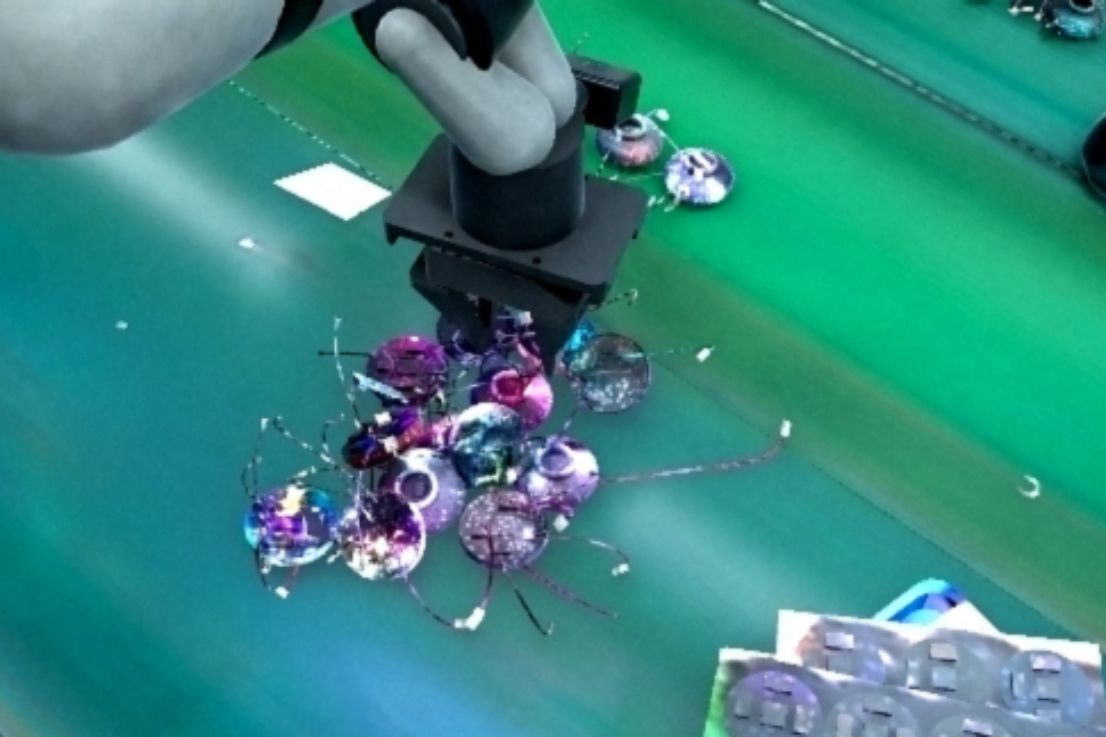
Q1. For this image, determine the depth of the circuit panel at x=1041, y=665.
1) 58 cm
2) 116 cm
3) 82 cm
A1. 1

Q2. Before I go further, how long is the circuit panel at x=1041, y=665?
1) 4 cm
2) 6 cm
3) 15 cm
4) 9 cm
A2. 3

